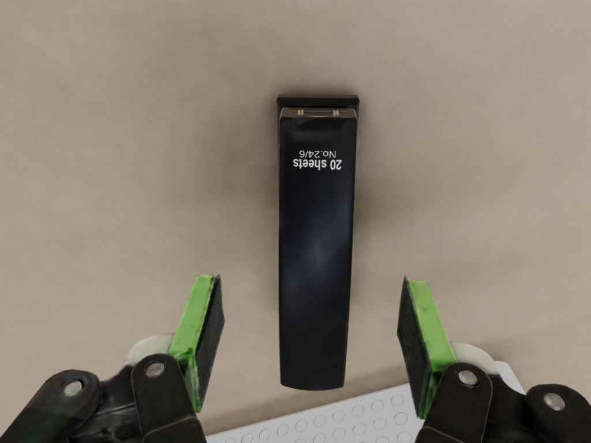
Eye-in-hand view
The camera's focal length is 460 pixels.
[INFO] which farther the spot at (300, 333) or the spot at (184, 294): The spot at (184, 294).
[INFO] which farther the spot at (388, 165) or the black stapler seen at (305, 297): The spot at (388, 165).
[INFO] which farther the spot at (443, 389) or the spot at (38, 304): The spot at (38, 304).
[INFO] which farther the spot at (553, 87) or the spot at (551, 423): The spot at (553, 87).
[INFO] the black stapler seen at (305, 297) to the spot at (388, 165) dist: 0.072 metres.
